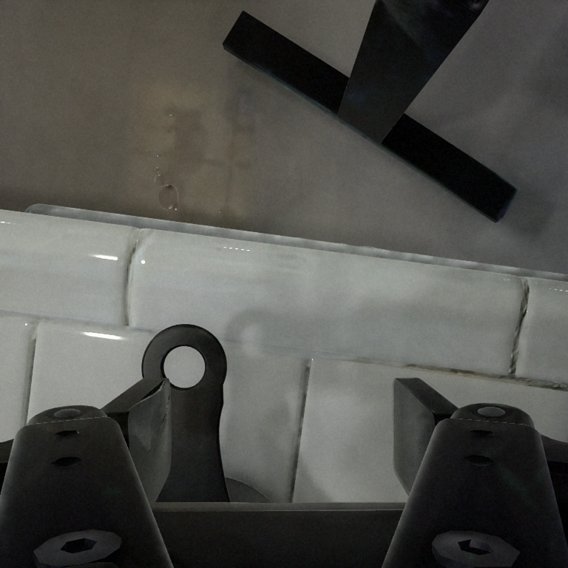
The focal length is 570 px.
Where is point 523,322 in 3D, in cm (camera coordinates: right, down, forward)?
(9.6, 1.5, 22.7)

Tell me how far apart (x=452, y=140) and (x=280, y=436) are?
102.5cm

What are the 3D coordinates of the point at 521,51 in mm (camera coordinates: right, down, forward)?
(471, -460, 1126)

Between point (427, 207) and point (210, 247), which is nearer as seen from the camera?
point (210, 247)

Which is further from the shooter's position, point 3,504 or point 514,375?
point 514,375

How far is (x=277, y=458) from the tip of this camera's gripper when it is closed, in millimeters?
101

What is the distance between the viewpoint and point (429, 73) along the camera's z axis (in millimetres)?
672

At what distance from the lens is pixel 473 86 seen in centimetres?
112.9

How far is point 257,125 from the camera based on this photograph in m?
1.133

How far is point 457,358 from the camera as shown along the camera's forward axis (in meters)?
0.229

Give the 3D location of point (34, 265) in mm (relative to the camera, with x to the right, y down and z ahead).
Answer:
(-100, -8, 227)

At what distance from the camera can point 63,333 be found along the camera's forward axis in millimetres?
229

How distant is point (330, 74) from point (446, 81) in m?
0.248

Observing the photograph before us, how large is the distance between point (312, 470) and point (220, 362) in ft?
0.276

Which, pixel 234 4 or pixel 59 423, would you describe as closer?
pixel 59 423

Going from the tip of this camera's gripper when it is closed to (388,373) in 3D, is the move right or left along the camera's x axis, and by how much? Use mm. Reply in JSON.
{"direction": "right", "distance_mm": 43}

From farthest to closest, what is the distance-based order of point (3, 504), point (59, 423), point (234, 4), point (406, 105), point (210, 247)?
1. point (234, 4)
2. point (406, 105)
3. point (210, 247)
4. point (59, 423)
5. point (3, 504)

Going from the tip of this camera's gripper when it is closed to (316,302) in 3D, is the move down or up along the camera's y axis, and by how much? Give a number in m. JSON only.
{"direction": "up", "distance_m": 0.025}

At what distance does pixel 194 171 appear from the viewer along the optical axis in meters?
1.136

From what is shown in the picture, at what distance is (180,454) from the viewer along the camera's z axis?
171 millimetres

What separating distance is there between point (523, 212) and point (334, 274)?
1030 mm

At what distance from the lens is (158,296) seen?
22.8 centimetres

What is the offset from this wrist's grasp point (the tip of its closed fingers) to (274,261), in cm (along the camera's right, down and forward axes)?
(-0.3, -4.1, 8.8)

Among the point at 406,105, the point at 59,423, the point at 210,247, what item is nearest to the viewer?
the point at 59,423

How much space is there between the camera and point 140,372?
229 millimetres

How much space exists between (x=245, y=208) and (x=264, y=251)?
0.925m

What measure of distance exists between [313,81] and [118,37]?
404 millimetres
